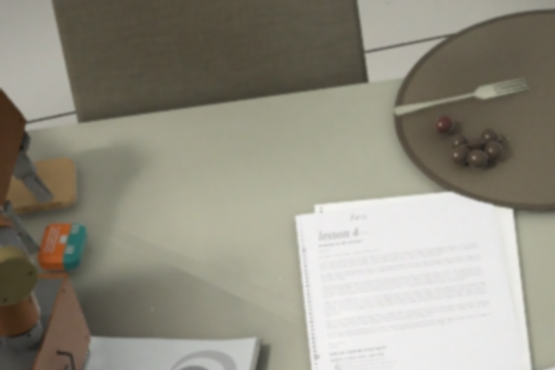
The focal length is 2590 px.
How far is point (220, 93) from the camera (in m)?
2.943
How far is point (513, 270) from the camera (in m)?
2.674
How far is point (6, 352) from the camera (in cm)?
223.6
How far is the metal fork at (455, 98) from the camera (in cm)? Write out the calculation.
Real span ≈ 15.1 cm
Opposite edges: (393, 111), (526, 84)
Span in pixels = √((526 - 393)² + (111 - 84)²) = 136 px
Depth = focal length × real span / span in pixels = 2590 × 15.1 / 136 = 287.6 cm
